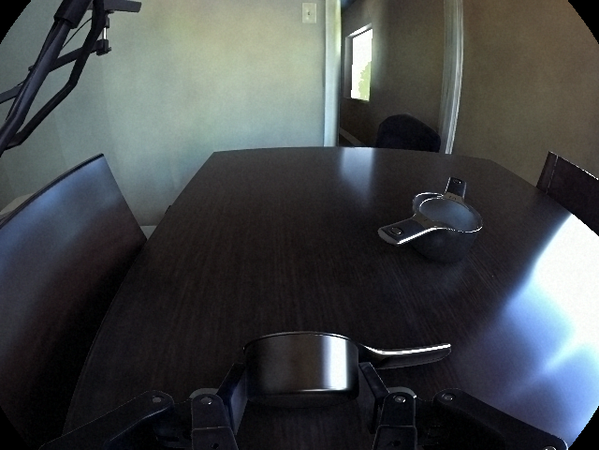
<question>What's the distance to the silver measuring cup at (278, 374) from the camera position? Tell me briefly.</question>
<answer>8.8 cm.</answer>
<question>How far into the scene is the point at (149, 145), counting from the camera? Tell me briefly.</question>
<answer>Estimated at 116.5 cm.</answer>
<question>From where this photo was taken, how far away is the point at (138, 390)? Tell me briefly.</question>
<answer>Around 11.2 cm.</answer>
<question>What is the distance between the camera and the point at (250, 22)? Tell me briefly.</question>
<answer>The camera is 88.3 cm from the point at (250, 22).</answer>
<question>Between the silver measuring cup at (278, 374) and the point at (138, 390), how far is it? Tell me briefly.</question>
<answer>About 11.7 cm.</answer>
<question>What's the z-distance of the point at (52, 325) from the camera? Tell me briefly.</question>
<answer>Depth: 13.0 cm.</answer>
